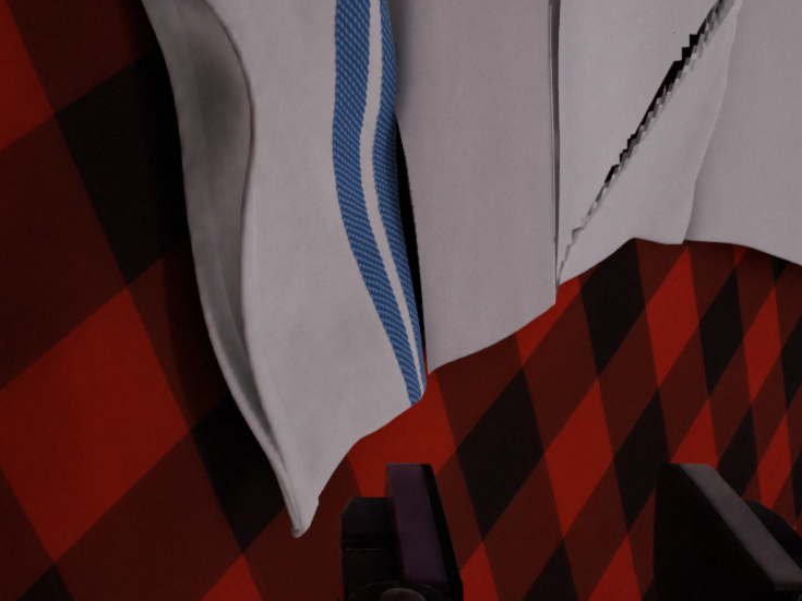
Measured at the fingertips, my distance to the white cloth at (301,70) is 13 cm.
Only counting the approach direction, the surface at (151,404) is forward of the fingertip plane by 7 cm.
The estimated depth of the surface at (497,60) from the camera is 31 cm.
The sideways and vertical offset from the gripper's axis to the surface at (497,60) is 2 cm to the right and 6 cm up.
